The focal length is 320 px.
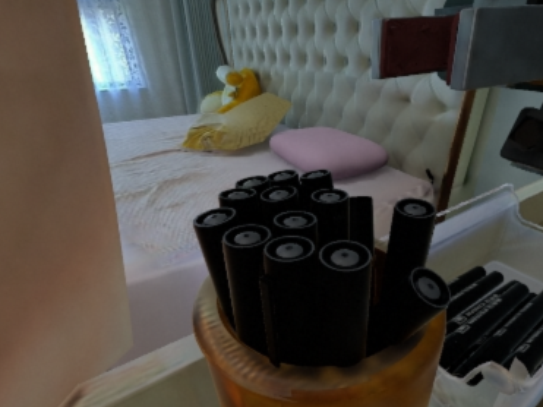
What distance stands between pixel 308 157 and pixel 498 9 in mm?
1176

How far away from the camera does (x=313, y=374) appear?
88 mm

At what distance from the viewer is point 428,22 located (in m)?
0.107

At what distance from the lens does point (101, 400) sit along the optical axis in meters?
0.155

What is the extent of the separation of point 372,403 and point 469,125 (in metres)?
1.136

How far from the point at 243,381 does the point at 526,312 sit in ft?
0.727

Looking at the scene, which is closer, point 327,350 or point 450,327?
point 327,350

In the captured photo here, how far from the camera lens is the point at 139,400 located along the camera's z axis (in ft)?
0.529

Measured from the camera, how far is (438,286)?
86 mm

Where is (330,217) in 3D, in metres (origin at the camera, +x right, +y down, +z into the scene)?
(0.022, 0.005, 0.109)

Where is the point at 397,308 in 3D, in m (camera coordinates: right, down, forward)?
(0.037, 0.030, 0.085)

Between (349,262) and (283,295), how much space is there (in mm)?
19

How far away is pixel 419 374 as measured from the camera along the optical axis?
8.7cm

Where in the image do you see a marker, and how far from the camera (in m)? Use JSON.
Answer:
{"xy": [510, 337], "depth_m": 0.179}

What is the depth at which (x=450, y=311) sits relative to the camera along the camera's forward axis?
222 mm

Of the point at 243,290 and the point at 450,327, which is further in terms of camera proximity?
the point at 450,327

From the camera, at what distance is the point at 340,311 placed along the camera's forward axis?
0.079 metres
